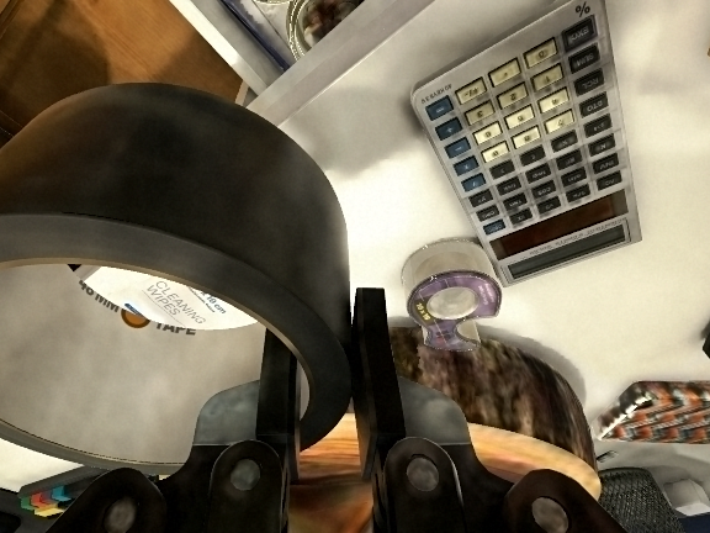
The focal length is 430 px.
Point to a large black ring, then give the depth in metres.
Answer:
[187, 191], 0.067 metres

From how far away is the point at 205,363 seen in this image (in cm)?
14.0

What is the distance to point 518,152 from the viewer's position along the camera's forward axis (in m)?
0.193

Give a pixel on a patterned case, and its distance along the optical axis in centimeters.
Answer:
(628,421), 37.1 centimeters

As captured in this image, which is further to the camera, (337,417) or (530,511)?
(337,417)

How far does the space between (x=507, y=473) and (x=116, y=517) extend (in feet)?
0.976

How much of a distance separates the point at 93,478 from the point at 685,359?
0.569 m

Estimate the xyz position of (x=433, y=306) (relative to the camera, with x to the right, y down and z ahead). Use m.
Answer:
(0.044, 0.023, 0.251)

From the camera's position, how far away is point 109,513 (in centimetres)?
6.1

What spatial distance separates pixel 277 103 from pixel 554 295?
0.202m

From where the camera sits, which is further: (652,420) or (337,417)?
(652,420)

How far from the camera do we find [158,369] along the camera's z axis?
134 millimetres

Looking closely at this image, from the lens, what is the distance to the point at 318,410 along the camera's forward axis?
9.9 centimetres

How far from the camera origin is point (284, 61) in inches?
15.25

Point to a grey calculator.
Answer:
(486, 110)

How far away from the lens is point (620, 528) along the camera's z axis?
67mm

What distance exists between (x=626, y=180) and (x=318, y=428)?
18.4 cm

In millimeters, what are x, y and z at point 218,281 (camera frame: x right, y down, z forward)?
(-22, 2, 67)

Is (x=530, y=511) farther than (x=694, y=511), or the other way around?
(x=694, y=511)

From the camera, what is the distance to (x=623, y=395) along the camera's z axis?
1.196 feet

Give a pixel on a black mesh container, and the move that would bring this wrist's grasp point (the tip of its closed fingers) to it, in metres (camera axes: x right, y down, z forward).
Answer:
(639, 475), offset (0.309, 0.212, 0.379)

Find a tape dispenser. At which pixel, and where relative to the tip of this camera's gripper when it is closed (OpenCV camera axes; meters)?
[435,269], offset (0.049, -0.010, 0.119)

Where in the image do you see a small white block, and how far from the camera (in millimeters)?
[679,495], 502 millimeters
